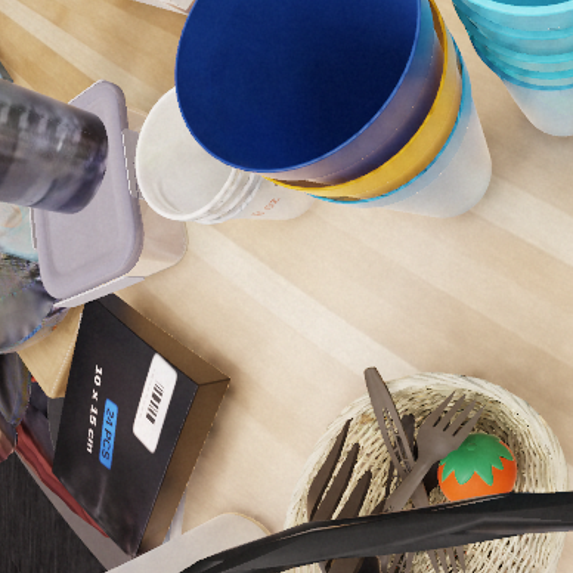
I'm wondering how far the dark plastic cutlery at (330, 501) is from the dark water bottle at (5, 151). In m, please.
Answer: 0.311
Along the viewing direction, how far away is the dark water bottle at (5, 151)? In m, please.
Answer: 0.313
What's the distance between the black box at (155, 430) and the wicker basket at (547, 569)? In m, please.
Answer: 0.272
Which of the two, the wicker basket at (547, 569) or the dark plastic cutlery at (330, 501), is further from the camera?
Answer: wicker basket
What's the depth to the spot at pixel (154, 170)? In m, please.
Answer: 0.318
